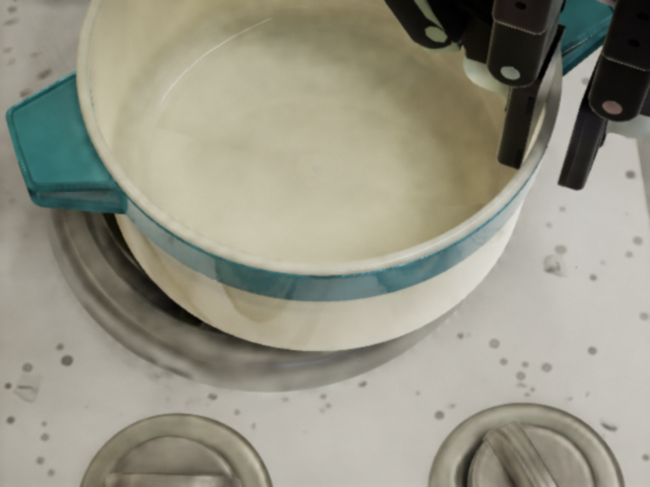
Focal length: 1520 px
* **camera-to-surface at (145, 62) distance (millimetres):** 443
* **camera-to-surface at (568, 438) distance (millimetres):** 413
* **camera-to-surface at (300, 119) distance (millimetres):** 446
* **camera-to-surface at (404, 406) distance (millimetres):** 428
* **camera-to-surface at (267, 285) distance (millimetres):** 369
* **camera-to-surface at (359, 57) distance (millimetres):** 457
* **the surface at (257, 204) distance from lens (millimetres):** 433
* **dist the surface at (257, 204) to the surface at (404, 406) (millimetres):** 71
